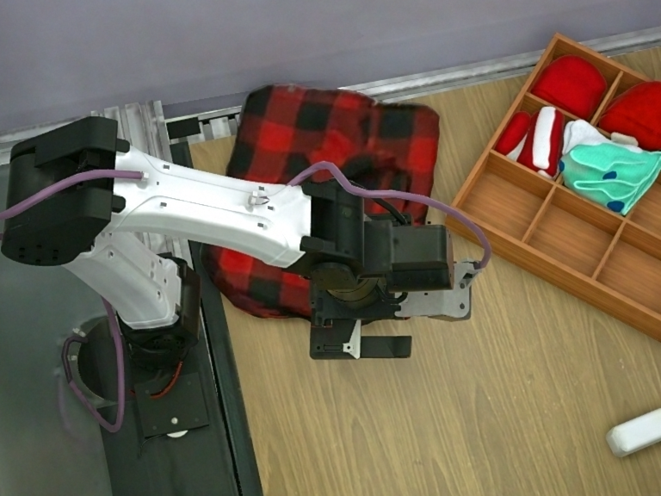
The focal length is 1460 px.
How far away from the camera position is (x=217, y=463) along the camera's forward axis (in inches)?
59.70

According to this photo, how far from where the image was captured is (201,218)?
47.29 inches

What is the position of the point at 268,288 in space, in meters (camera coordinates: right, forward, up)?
(-0.067, 1.590, -0.044)

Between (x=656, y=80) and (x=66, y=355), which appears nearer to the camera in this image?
(x=66, y=355)

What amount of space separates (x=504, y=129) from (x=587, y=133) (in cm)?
9.5

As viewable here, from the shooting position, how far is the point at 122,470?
1.51 metres

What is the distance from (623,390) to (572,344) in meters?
0.07

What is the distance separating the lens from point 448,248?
4.337ft

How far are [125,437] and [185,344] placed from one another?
149 mm

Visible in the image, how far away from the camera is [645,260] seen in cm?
160.9

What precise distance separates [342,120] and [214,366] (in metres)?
0.32

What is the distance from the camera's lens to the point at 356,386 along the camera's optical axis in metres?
1.56

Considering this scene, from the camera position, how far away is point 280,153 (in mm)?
1655

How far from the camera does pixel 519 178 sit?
1627mm

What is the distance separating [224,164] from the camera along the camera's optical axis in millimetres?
1658

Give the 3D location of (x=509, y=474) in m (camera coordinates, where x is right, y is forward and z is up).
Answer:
(0.186, 1.519, -0.237)

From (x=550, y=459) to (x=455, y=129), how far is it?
0.40m

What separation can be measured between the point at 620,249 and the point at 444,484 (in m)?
0.33

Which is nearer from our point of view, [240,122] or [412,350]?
[412,350]

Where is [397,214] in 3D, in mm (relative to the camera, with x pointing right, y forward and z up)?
(61, 1331, 30)

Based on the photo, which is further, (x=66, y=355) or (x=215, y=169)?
(x=215, y=169)
